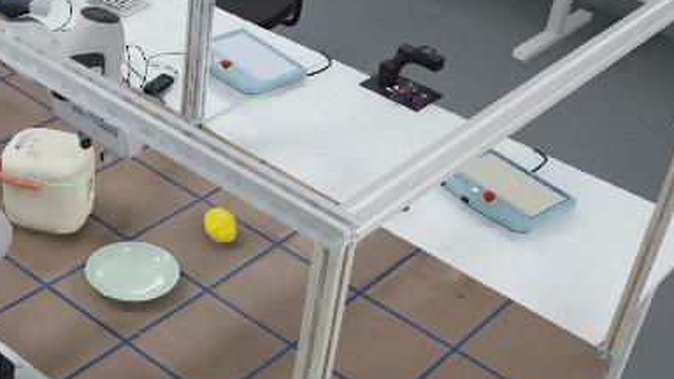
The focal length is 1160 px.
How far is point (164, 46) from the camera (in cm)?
348.4
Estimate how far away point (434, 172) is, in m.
1.210
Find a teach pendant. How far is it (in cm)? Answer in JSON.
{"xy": [271, 67], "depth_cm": 337.4}
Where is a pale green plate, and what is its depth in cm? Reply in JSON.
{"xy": [127, 262], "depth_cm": 251.7}
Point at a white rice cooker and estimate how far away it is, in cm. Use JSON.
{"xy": [58, 202], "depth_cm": 250.4}
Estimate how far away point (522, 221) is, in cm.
287.4
